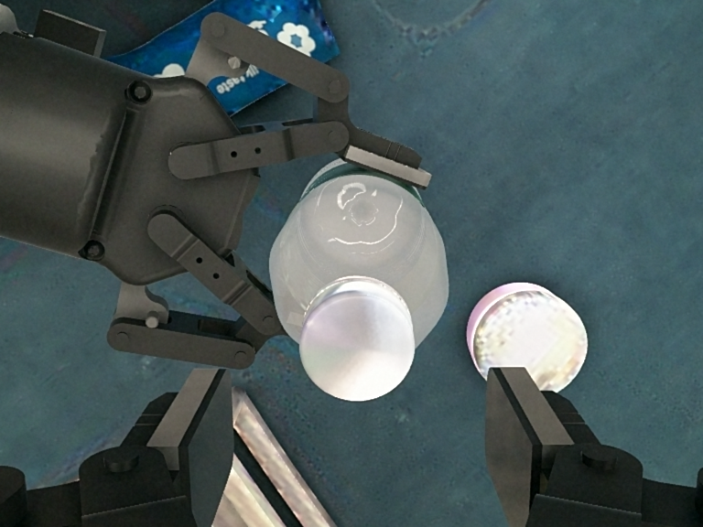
Check: point (x=113, y=115) nearer than 10 cm to camera? (Y/N) -> N.
Find the distance between point (x=119, y=409) and the camera. Give it in centimeters. -> 44.3 cm.
the depth at point (x=535, y=174)? Give it in centimeters. -> 41.3 cm.
